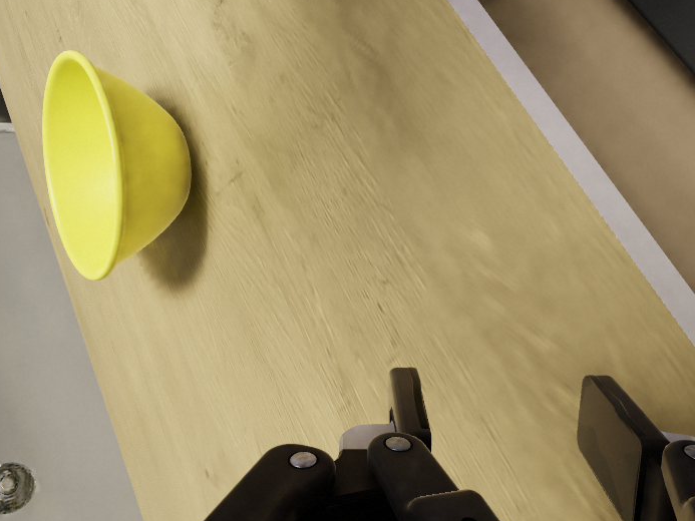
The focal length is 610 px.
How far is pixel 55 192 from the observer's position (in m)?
0.529

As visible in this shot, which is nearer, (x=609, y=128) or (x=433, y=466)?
(x=433, y=466)

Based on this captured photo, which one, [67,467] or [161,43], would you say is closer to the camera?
[161,43]

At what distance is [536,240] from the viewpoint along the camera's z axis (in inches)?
10.00

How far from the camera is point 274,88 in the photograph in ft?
1.256

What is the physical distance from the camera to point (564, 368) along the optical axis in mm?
252

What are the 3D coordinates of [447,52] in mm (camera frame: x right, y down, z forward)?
(45, -94, 275)

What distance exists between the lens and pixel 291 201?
0.386 metres

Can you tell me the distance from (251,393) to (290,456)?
35.8 cm

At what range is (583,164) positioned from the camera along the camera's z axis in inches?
9.73

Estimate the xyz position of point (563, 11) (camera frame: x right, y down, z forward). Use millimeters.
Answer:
(133, -153, 374)

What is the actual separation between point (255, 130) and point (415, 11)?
0.509ft

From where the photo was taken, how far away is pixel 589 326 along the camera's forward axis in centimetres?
24.1

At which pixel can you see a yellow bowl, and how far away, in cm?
[98, 124], 52.4 cm

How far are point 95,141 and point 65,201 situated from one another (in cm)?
5.8

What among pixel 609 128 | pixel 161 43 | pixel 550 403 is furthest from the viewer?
pixel 161 43

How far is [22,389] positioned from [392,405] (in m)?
1.082

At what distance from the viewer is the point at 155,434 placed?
62.9 cm
